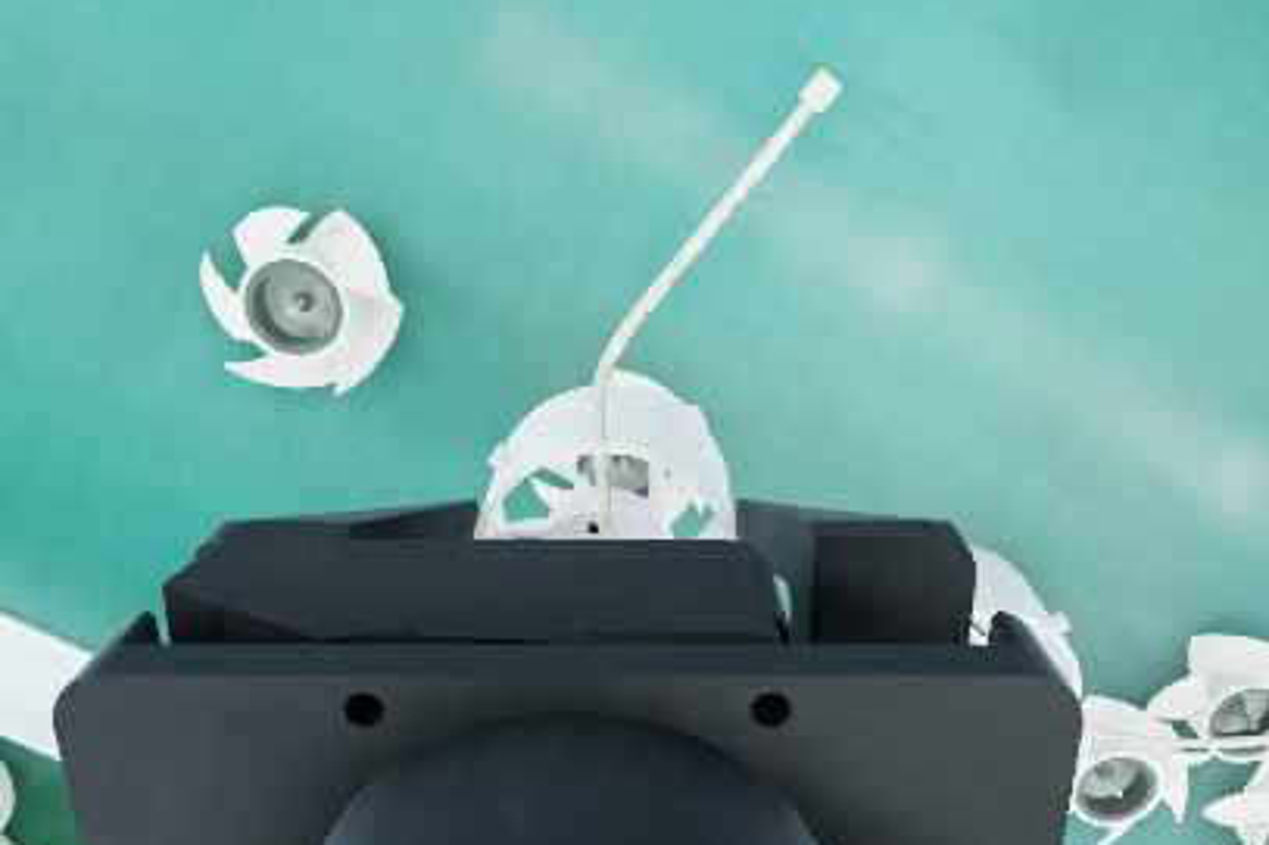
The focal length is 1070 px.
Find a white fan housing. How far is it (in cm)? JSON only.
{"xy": [656, 425], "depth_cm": 20.2}
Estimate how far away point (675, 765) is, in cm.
10.0
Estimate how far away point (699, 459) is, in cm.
20.1
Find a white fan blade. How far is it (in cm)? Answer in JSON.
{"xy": [335, 335], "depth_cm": 24.5}
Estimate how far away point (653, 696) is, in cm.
10.5
